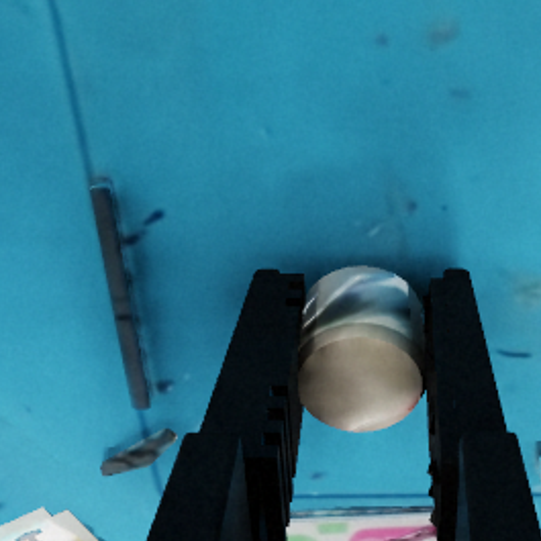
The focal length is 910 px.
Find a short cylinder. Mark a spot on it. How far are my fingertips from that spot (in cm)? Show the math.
Where the fingertips would meet: pixel (362, 315), depth ≈ 13.6 cm
Short cylinder: pixel (372, 313), depth ≈ 12.2 cm
Ahead = object depth − fingertip depth = 12.2 − 13.6 = -1.4 cm
Right of the fingertips ≈ 0.2 cm
Down from the fingertips ≈ -0.2 cm
Straight-line distance = √(ahead² + right² + down²) = √((-1.4)² + 0.2² + (-0.2)²) = 1.4 cm
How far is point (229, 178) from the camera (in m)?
0.132
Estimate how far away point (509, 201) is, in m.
0.135
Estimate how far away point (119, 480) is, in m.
0.165
